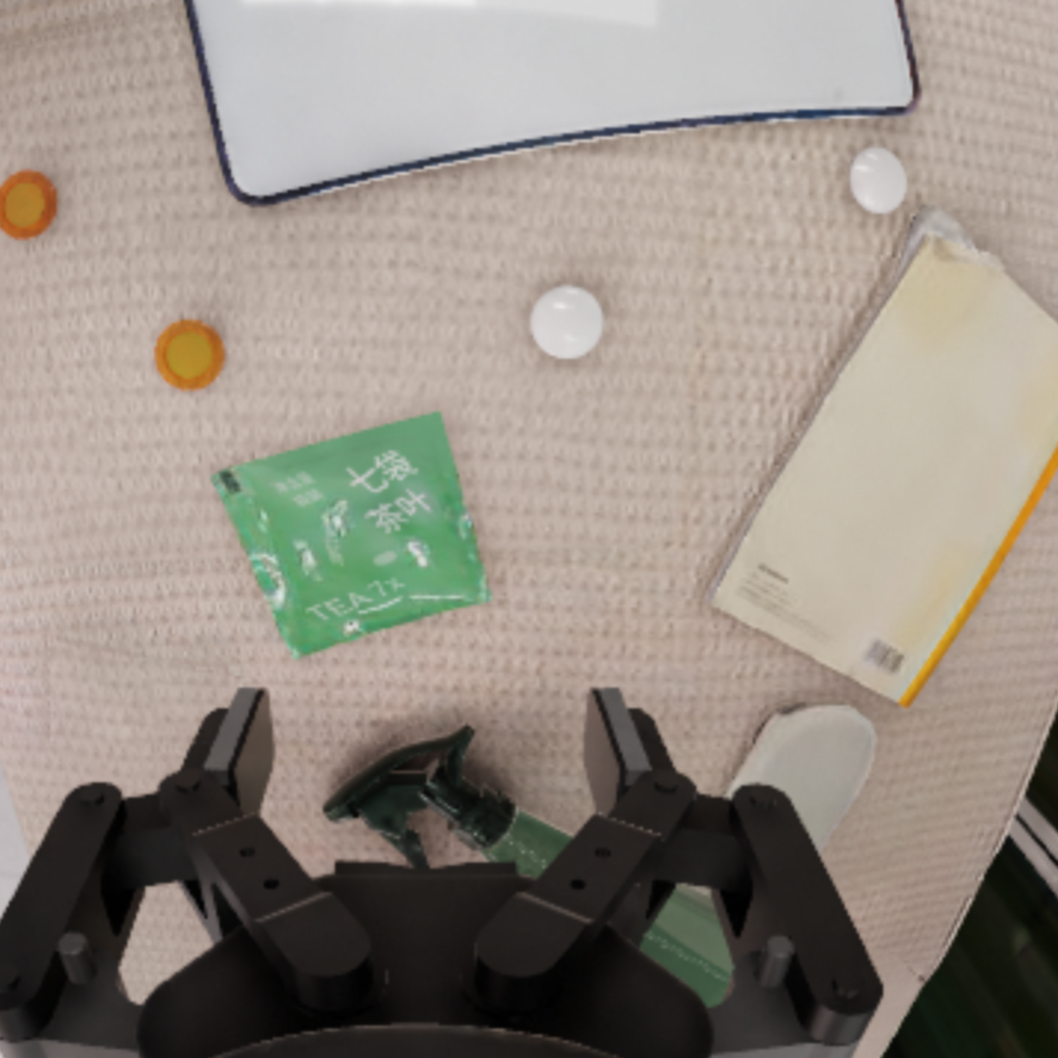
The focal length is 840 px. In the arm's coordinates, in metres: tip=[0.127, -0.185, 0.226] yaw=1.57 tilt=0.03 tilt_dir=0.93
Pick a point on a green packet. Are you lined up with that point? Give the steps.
Green packet: pixel (330, 549)
Where the gripper would land: (423, 511)
Gap right in the image ~ -0.039 m
Gap up in the image ~ -0.016 m
Image right, in the arm's axes = (cos(yaw), sin(yaw)) = (cos(1.57), sin(1.57)) = (0.001, 1.000)
Image up, in the arm's axes = (-sin(yaw), cos(yaw)) = (-1.000, 0.001)
Move = gap right * image right + gap up * image up = -0.039 * (0.001, 1.000) + (-0.016) * (-1.000, 0.001) = (0.016, -0.039) m
Goal = tip + move = (0.127, -0.185) + (0.016, -0.039) = (0.143, -0.224) m
Distance to move = sqrt(0.016**2 + (-0.039)**2) = 0.042 m
Lined up (within 0.02 m)? 0.042 >= 0.02, so no
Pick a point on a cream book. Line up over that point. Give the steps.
Cream book: pixel (837, 549)
Where the gripper would land: (423, 511)
Gap right in the image ~ 0.193 m
Gap up in the image ~ -0.018 m
Image right, in the arm's axes = (cos(yaw), sin(yaw)) = (cos(1.57), sin(1.57)) = (0.001, 1.000)
Image up, in the arm's axes = (-sin(yaw), cos(yaw)) = (-1.000, 0.001)
Move = gap right * image right + gap up * image up = 0.193 * (0.001, 1.000) + (-0.018) * (-1.000, 0.001) = (0.018, 0.193) m
Goal = tip + move = (0.127, -0.185) + (0.018, 0.193) = (0.145, 0.008) m
Distance to move = sqrt(0.018**2 + 0.193**2) = 0.194 m
Lined up to begin with (within 0.02 m)? 0.194 >= 0.02, so no
